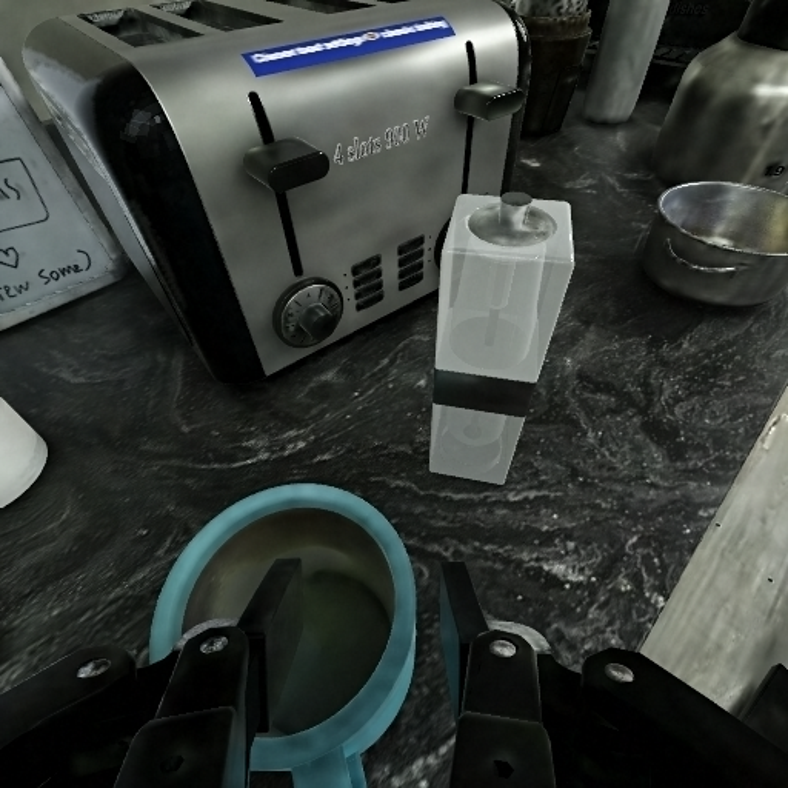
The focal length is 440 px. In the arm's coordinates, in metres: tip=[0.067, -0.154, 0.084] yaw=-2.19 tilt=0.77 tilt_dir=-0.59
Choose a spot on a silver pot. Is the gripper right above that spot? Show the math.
Silver pot: at (684, 208)
Where the gripper would land: (386, 654)
Error right in the picture: about 0.272 m
Error up in the picture: about 0.350 m
Picture right, in the arm's axes = (cos(yaw), sin(yaw)) = (cos(-2.19), sin(-2.19)) = (-0.580, -0.814)
Picture up, in the arm's axes = (-sin(yaw), cos(yaw)) = (0.814, -0.580)
Move = error right * picture right + error up * picture up = 0.272 * (-0.580, -0.814) + 0.350 * (0.814, -0.580) = (0.127, -0.424) m
New position = tip + move = (0.067, -0.154) + (0.127, -0.424) = (0.194, -0.578) m
Distance to move = sqrt(0.127^2 + (-0.424)^2) = 0.443 m
Lined up (within 0.02 m)? 0.443 >= 0.02, so no
